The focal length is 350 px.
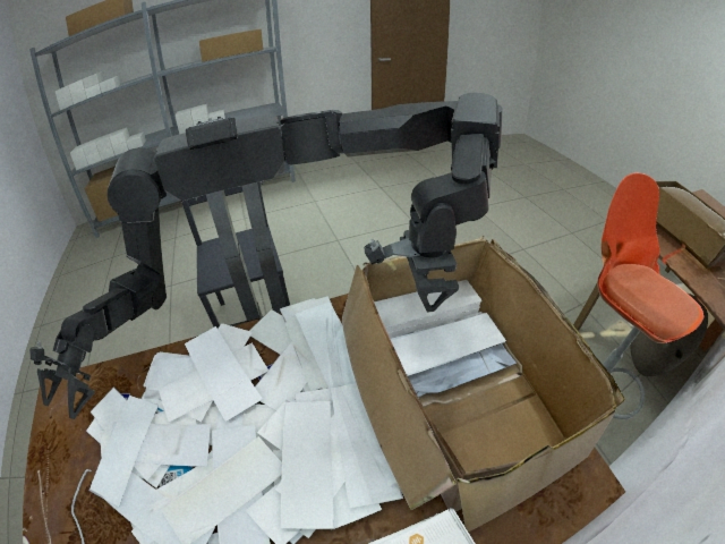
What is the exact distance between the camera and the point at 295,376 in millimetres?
740

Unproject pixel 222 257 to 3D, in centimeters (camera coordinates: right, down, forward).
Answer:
(-67.1, -6.8, 156.3)

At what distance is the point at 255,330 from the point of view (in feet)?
2.765

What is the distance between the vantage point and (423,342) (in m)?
0.767

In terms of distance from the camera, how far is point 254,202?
847 mm

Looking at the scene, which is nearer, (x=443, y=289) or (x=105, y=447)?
(x=443, y=289)

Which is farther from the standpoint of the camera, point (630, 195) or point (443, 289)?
point (630, 195)

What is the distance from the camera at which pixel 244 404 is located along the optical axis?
2.216ft

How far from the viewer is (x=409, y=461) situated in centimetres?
49.4

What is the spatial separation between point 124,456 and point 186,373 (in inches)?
10.20

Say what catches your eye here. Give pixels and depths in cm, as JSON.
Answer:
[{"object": "white flat rectangle", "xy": [309, 466], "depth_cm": 57.0}, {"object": "orange swivel chair", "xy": [644, 304], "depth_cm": 86.7}, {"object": "large brown cardboard box", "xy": [531, 421], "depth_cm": 63.6}]

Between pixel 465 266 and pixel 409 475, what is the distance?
0.521 meters

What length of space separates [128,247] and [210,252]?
0.927m

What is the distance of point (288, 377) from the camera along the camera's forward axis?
737 mm

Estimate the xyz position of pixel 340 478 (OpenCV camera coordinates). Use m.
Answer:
(-0.040, 0.379, 0.554)

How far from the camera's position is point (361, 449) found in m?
0.597

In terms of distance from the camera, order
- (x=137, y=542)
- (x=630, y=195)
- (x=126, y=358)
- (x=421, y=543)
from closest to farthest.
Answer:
(x=421, y=543) < (x=137, y=542) < (x=126, y=358) < (x=630, y=195)

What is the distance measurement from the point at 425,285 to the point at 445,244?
69mm
